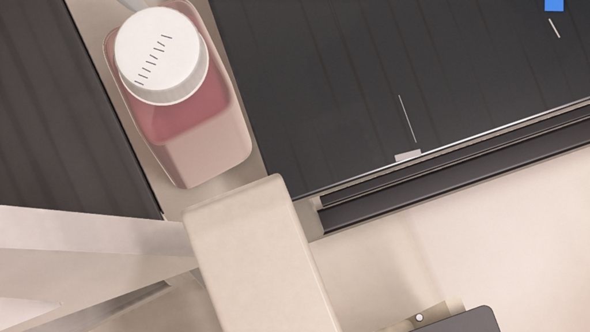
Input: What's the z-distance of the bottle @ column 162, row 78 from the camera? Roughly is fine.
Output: 73 cm
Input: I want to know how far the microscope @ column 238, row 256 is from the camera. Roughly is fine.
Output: 52 cm
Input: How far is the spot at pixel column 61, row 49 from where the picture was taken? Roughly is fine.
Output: 76 cm
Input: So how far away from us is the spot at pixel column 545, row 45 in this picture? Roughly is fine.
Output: 75 cm
